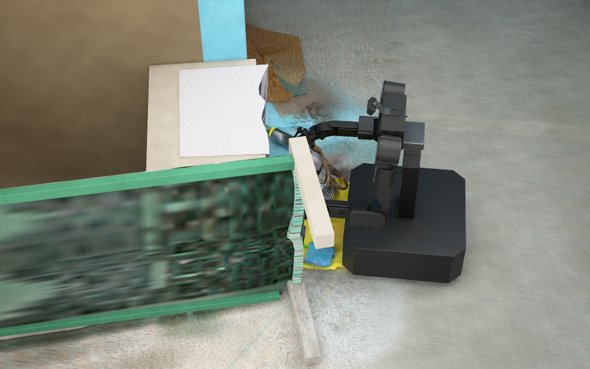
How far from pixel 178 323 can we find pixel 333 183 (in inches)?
44.95

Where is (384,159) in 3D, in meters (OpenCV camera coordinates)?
(0.400, -0.113, 4.093)

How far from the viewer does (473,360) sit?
430.3cm

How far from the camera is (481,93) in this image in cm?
559.3

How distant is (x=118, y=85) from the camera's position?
15.345ft

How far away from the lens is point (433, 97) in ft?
18.273

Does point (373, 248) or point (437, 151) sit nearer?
point (373, 248)

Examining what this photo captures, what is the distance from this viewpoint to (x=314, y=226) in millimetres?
3607

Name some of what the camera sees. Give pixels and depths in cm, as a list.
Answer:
- grey wooden plank [309, 331]: 432.5 cm
- metal water bottle [277, 132]: 531.0 cm

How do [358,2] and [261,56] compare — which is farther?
[358,2]

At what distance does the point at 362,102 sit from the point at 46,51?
1952 millimetres

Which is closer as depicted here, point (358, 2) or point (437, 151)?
point (437, 151)

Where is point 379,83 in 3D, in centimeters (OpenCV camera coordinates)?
(52.5, -62.9, 566.7)

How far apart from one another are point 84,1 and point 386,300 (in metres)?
2.063

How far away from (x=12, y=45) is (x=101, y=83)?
474 millimetres

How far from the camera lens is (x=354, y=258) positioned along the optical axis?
453.9 cm

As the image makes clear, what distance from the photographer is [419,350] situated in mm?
4342

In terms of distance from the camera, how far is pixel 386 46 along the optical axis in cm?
592.7
